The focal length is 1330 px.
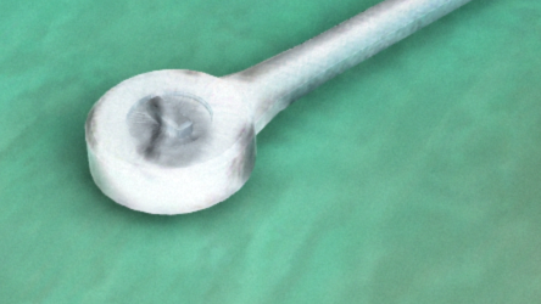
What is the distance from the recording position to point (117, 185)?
0.864 ft

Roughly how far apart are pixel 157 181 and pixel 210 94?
0.03 m

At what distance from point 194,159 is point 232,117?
0.01 metres

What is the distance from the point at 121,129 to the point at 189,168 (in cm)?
1.9

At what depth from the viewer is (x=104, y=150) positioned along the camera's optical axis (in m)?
0.26

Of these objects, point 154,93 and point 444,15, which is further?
point 444,15

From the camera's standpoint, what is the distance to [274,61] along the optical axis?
28.8 cm

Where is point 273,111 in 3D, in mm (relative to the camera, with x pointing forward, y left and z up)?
(281, -1, 9)

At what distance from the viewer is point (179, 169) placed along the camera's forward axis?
10.18 inches

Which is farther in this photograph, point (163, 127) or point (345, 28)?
point (345, 28)

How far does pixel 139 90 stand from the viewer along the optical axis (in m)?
0.28

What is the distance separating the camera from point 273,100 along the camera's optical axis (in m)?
0.28

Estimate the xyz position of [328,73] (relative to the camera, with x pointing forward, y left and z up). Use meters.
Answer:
(0.290, -0.012, 0.017)

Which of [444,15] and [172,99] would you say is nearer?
[172,99]

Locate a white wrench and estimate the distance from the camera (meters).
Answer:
(173, 145), 0.265 meters

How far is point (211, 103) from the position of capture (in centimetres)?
27.4

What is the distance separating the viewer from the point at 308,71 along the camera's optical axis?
11.27 inches
